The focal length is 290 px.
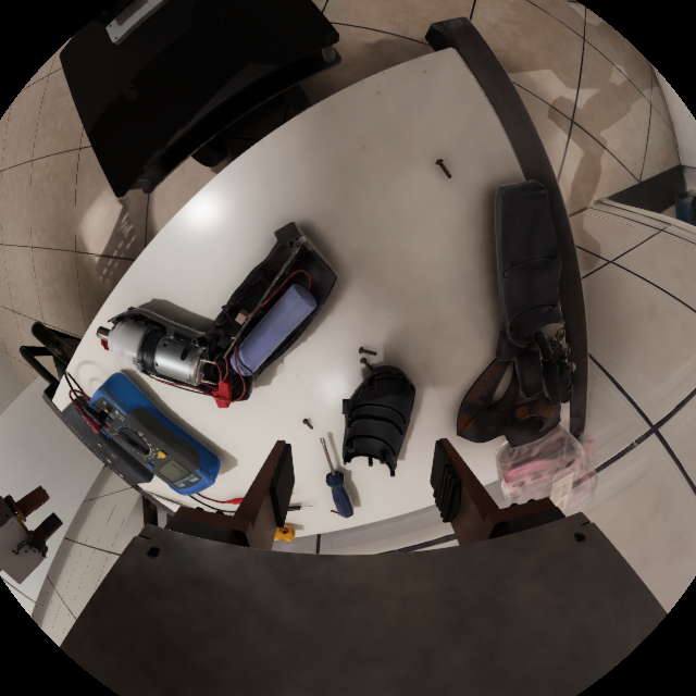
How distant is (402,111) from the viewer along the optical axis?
0.117 m

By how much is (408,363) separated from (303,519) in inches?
10.41

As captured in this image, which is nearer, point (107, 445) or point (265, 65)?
point (107, 445)

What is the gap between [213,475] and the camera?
23.6 cm

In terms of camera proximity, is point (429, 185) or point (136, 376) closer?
point (429, 185)

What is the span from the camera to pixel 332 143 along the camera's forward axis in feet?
0.420

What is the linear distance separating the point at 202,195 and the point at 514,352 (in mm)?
232

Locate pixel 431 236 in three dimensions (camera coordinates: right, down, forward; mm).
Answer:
(48, -65, 154)

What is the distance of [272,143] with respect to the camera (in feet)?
0.417

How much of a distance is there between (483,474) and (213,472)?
0.924 feet

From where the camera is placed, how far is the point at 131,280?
0.545 ft

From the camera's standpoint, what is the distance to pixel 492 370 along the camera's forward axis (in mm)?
197

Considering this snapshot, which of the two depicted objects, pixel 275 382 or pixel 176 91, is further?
pixel 176 91

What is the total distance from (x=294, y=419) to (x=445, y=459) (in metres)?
0.140

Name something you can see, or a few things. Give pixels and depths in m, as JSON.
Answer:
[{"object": "multimeter", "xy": [161, 444], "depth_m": 0.210}, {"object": "opened drill", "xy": [237, 343], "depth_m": 0.188}, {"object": "clear container", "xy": [506, 456], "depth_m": 0.230}, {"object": "blue screwdriver", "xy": [344, 496], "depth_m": 0.261}, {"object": "black housing", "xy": [368, 425], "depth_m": 0.227}]

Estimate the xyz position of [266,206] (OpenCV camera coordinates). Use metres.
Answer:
(-0.046, -0.081, 0.146)

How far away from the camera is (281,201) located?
0.476 feet

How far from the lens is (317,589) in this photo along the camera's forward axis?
5.1 centimetres
